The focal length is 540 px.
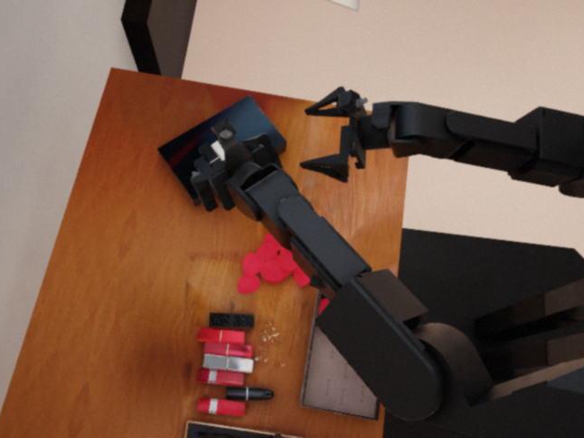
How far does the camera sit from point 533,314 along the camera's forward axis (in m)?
1.13

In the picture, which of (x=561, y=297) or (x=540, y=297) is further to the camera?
(x=540, y=297)

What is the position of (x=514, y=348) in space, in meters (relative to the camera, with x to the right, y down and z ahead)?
(0.488, 0.284, 1.199)

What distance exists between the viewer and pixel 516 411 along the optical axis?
1.783 ft

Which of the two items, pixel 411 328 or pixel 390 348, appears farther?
pixel 411 328

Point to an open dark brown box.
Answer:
[317,307]

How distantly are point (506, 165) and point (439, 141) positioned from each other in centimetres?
13.6

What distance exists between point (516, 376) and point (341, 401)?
25.86 inches

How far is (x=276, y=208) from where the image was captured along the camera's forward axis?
0.74 metres

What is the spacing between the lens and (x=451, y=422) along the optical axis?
58.4 centimetres

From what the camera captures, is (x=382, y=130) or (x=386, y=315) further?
(x=382, y=130)

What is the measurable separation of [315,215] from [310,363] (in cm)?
27.4

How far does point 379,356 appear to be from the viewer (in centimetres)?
61.1

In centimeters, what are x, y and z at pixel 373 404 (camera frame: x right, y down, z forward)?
(12.7, 28.9, 84.3)

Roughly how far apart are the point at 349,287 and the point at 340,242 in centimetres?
7.9

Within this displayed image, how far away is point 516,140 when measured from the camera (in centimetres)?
83.7

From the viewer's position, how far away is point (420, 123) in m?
0.82

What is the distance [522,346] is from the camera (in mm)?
1163
